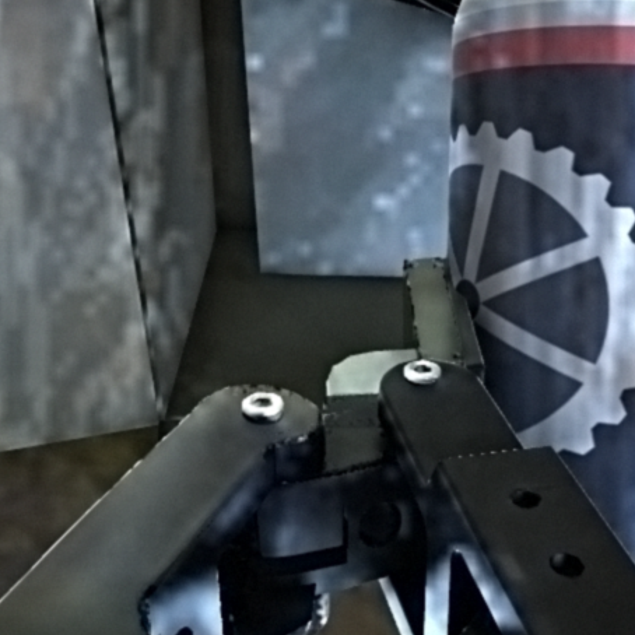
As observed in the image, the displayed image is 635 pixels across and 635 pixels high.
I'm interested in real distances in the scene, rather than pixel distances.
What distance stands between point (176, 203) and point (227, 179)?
77 mm

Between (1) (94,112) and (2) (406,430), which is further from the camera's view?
(1) (94,112)

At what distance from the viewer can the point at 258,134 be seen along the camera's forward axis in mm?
422

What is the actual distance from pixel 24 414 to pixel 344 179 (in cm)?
15.0

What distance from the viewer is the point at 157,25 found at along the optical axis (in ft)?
1.132

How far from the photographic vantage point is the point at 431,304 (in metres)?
0.152

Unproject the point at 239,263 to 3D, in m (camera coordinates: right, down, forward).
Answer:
(-0.031, -0.022, 0.449)

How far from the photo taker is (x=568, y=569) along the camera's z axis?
9.1cm

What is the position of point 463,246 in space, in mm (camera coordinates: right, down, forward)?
(20, -10, 153)

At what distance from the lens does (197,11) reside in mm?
410

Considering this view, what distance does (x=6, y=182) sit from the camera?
297mm

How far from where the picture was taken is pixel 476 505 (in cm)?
9.6

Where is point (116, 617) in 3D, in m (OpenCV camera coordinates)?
(-0.016, 0.024, 0.091)

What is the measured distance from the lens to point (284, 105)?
41.6 centimetres

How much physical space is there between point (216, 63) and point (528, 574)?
1.195 feet

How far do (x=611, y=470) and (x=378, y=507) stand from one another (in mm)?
33

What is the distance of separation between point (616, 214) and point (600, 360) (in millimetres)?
19

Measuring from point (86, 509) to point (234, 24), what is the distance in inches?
12.27

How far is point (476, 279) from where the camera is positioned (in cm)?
15.0
